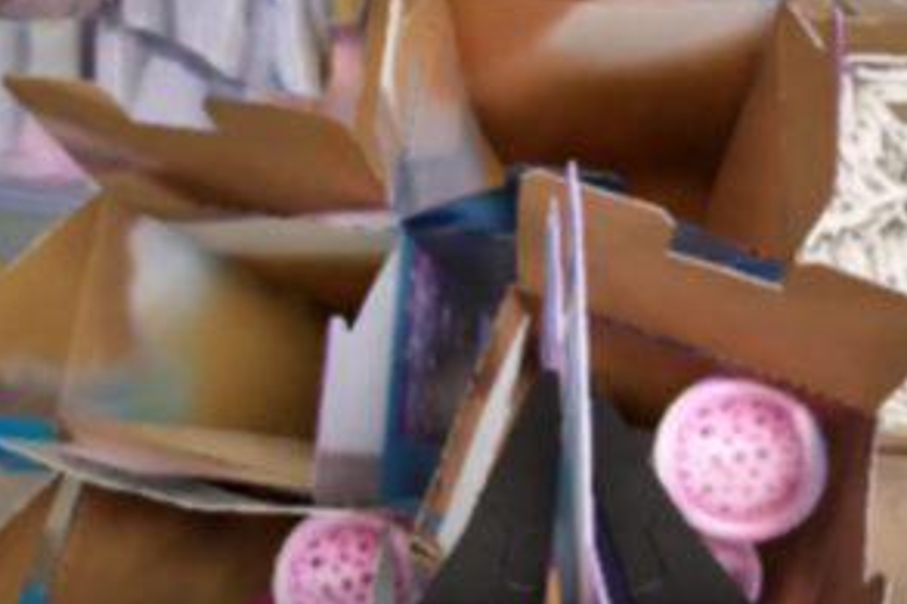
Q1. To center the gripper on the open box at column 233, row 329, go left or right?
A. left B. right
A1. A.

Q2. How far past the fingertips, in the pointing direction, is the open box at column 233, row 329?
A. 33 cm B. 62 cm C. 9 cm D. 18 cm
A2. D.

